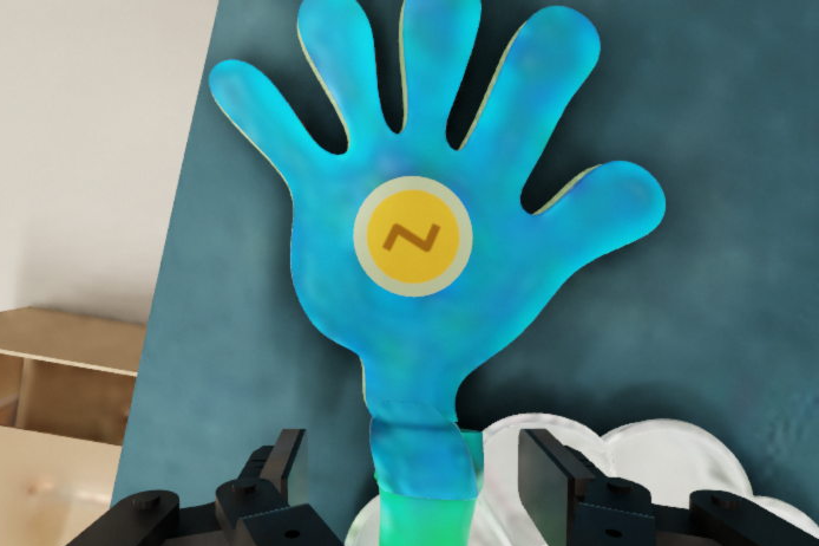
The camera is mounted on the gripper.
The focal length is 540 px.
Operator: Which way and how far, on each of its three axes, should the hand travel to reach point column 281, row 409?
Robot: 1.6 inches left, 0.3 inches up, 0.9 inches forward.
Operator: What two moves in the plane normal to the approach direction would put the TCP in line with point column 321, row 134?
Robot: 1.1 inches left, 3.9 inches up.
Operator: How far is point column 489, row 33 beyond where the jaws currently end, along the gripper axis?
Robot: 0.9 inches.
Operator: Where does point column 489, row 33 sit laterally compared with the fingertips?
Robot: 1.0 inches right.
Operator: In the direction the gripper is pointing, how far off is point column 321, row 134?
Robot: 0.9 inches.
Operator: What is the up/down distance the TCP must travel in the tool frame to align with point column 489, row 33?
Robot: 5.1 inches up.
